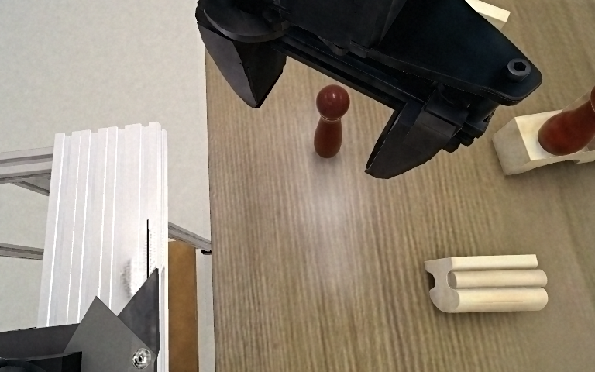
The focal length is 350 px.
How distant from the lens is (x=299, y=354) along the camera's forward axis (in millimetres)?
208

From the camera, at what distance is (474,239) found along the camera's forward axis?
22.3 centimetres

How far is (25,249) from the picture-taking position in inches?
25.76

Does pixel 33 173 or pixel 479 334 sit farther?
pixel 33 173

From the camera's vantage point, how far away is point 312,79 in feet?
0.854

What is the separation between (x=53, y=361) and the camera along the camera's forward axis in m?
0.195

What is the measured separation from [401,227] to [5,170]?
30.9 cm

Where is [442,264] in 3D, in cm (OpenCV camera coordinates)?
(8.3, 4.5, 19.7)

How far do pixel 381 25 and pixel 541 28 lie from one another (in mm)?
270

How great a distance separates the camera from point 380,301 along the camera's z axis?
8.45 inches

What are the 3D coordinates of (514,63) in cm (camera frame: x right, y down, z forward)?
(4.9, -2.8, 7.8)

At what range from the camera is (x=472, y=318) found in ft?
0.690

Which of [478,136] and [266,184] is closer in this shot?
[478,136]

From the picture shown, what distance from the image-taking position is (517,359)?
0.203 metres

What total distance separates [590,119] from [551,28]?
0.443 feet

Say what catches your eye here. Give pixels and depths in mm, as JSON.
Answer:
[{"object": "dark red wooden pin", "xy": [557, 132], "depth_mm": 194}, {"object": "grooved light wooden block", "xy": [469, 300], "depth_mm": 181}, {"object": "thin light wooden rod", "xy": [465, 278], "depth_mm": 184}]

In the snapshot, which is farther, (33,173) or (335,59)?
(33,173)

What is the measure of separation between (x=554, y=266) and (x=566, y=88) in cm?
13.1
